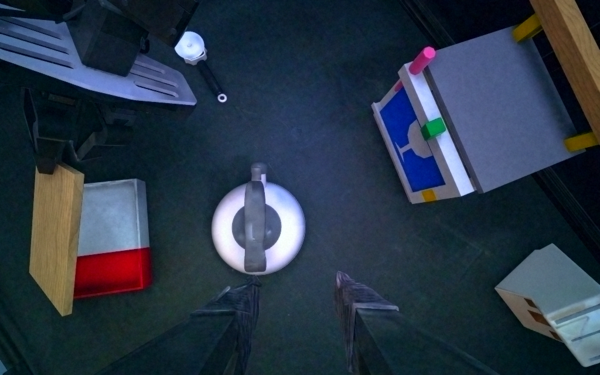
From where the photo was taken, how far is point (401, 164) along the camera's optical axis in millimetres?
399

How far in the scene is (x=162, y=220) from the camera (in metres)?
0.405

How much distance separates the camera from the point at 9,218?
0.386 meters

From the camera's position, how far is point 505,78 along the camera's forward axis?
0.310 m

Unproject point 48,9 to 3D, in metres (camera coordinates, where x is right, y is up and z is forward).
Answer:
(-0.307, 0.218, 0.363)

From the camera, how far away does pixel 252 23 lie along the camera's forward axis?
45.6cm

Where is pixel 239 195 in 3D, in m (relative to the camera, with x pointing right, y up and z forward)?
(-0.074, -0.010, 0.363)

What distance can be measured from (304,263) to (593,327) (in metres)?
0.329

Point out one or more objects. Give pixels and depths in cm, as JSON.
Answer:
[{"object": "toy pizza cutter", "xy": [188, 46], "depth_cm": 42.9}, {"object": "panel", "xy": [55, 264], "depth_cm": 25.8}, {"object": "pink rod", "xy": [414, 67], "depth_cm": 29.8}, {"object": "dishwasher", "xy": [490, 90], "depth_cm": 30.6}]

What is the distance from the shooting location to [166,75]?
260mm

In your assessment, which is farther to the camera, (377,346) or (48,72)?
(48,72)

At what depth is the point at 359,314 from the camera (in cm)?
7.6

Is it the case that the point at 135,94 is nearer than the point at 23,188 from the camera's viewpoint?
Yes

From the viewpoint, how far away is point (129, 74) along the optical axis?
8.86 inches

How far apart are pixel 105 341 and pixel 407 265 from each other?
1.364ft

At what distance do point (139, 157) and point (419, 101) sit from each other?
0.366m

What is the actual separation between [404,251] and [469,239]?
104 mm

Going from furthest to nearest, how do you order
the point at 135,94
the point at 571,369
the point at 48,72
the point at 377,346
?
the point at 571,369
the point at 135,94
the point at 48,72
the point at 377,346
